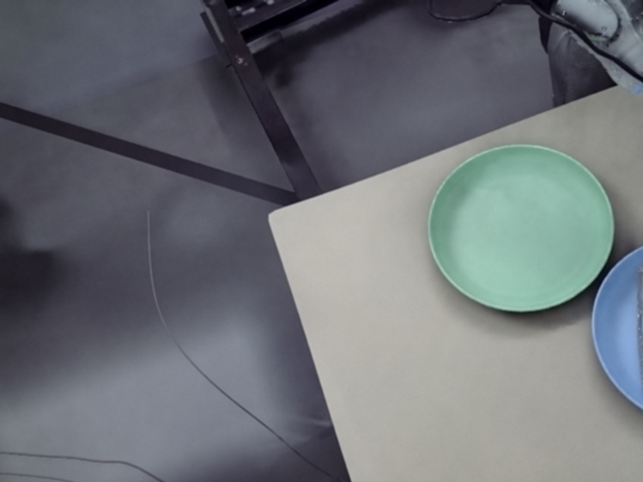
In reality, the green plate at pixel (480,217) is 191 mm wide.
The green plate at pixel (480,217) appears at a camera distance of 957 mm.
